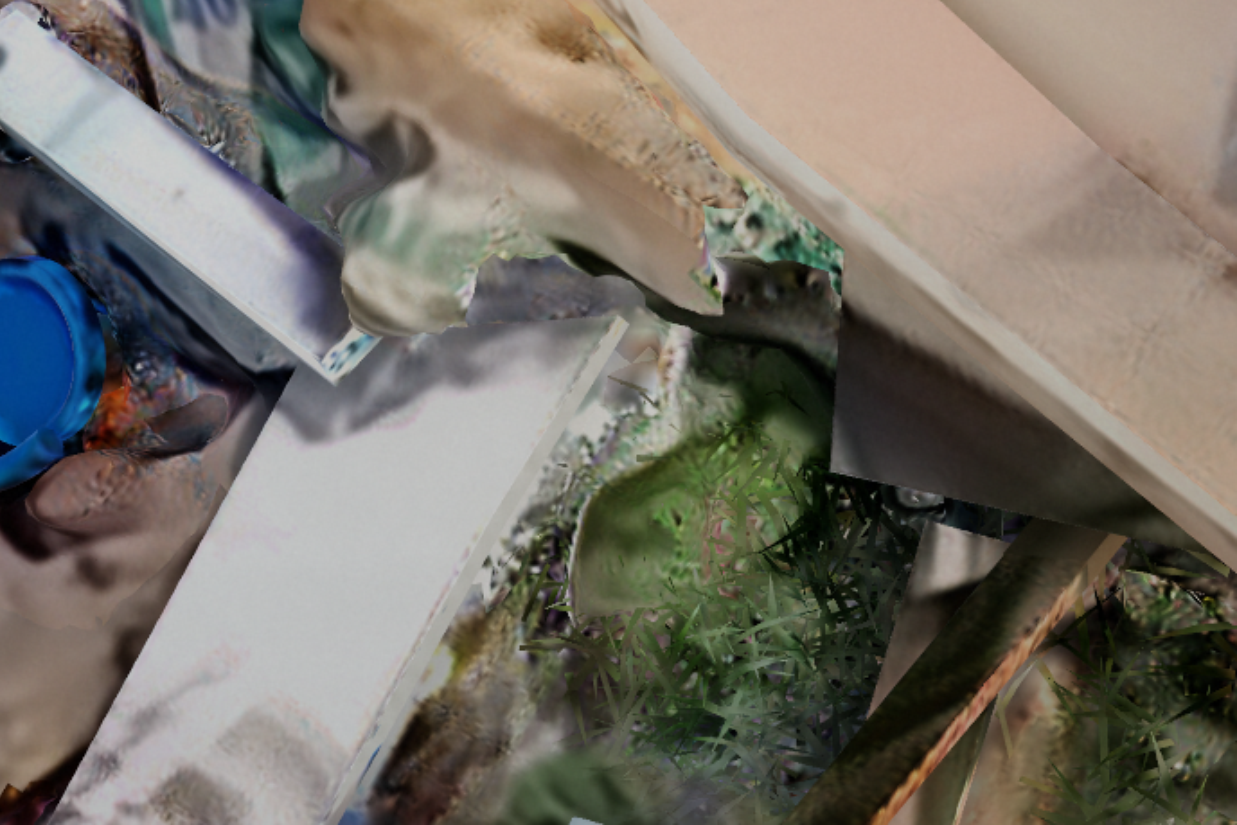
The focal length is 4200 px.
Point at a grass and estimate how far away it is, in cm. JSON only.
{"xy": [772, 734], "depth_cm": 128.1}
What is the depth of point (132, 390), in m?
1.35
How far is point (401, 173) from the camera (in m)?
1.24
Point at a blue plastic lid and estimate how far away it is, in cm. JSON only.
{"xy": [18, 344], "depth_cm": 133.1}
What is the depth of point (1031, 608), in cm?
123.3
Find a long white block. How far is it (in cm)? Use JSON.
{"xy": [297, 284], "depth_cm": 126.3}
